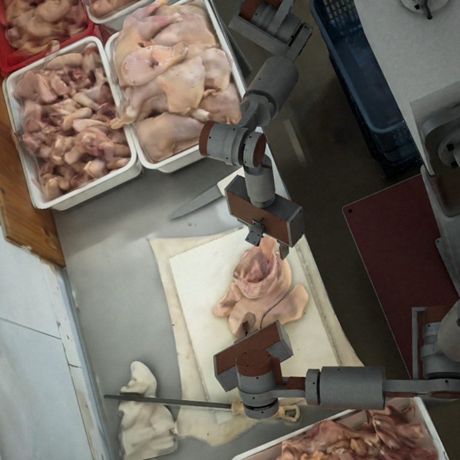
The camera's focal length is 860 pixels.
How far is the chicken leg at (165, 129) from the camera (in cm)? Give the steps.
Physical span ≈ 12.0 cm
Opposite edges: (151, 101), (176, 150)
Span in pixels = √((176 − 151)² + (150 − 101)²) = 55 px
Distance from the camera = focal length × physical span ÷ span in pixels = 860 × 12.0 ÷ 55 = 187.6 cm
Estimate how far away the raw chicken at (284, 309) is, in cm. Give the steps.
Physical span ≈ 4.9 cm
Opposite edges: (278, 303), (295, 319)
Span in pixels = √((295 − 278)² + (319 − 303)²) = 23 px
Distance from the camera = focal length × physical span ÷ span in pixels = 860 × 4.9 ÷ 23 = 183.2 cm
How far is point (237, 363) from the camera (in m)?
1.471
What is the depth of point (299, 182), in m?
2.875
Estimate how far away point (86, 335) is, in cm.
193.6
